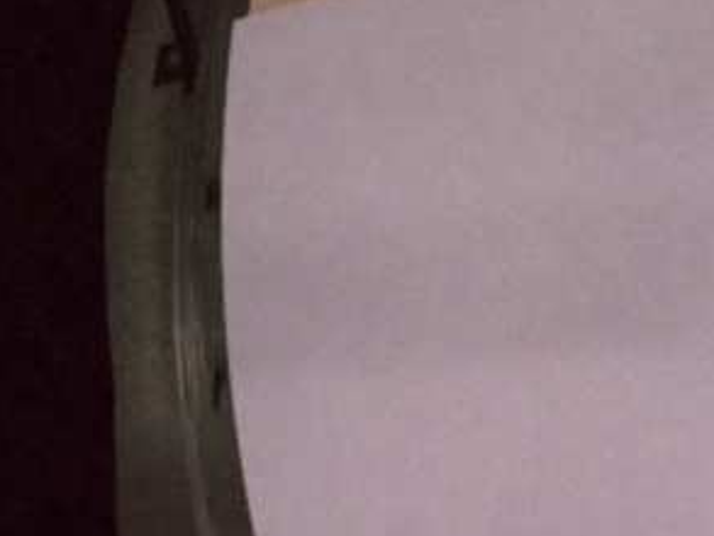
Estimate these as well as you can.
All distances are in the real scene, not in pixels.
the point at (281, 373) ↔ the point at (488, 300) distance: 0.153 metres.
the point at (549, 400) depth: 0.316 metres.
closer one (the point at (678, 442), the point at (281, 373)): The point at (678, 442).
the point at (386, 215) depth: 0.368 metres.
the point at (617, 23) observed depth: 0.336 metres.
